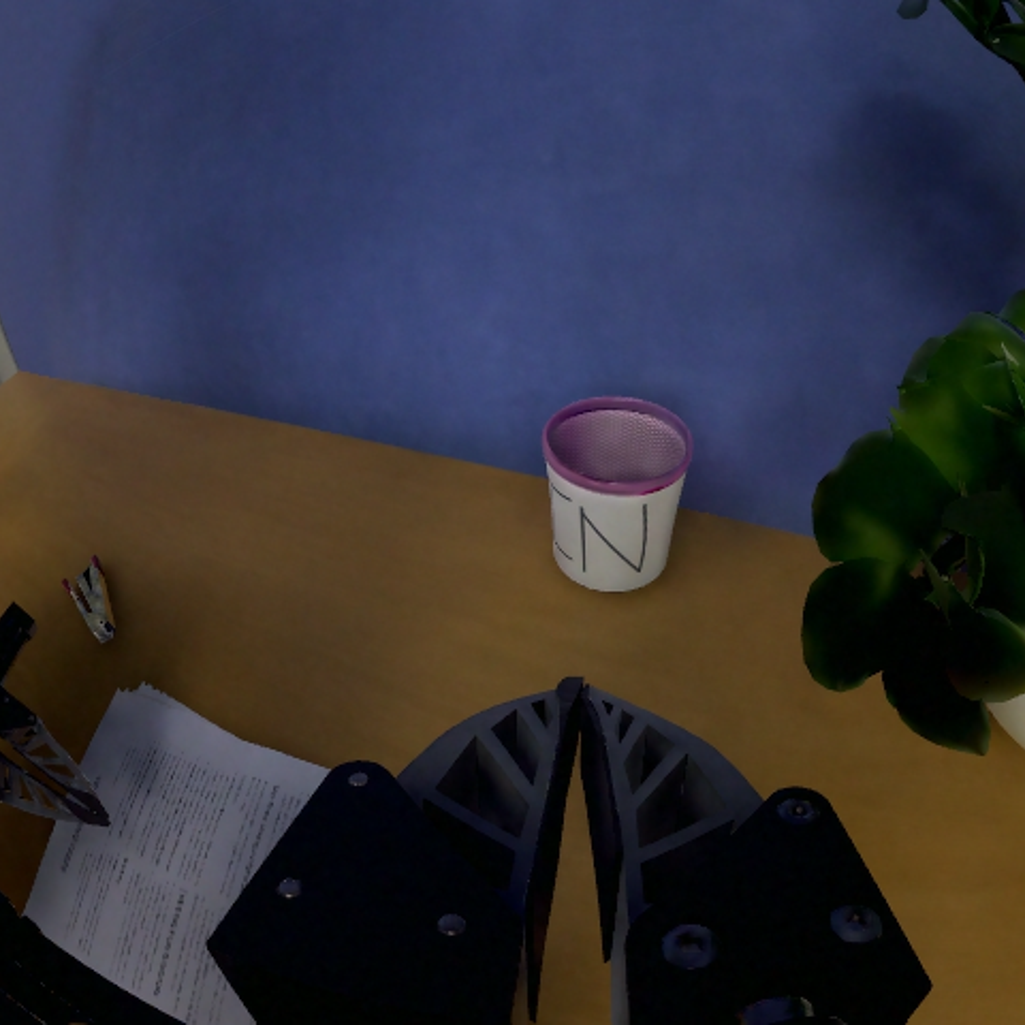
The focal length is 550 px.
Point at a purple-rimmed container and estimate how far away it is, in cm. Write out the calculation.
Position in the image: (609, 462)
Opposite edges: (618, 397), (618, 591)
Span in pixels = 591 − 397 = 194 px
Real span ≈ 12.5 cm
Distance from the camera = focal length × real span / span in pixels = 550 × 12.5 / 194 = 35.4 cm
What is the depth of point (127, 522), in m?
0.386
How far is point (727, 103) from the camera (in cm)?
23.2
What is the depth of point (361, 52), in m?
0.250
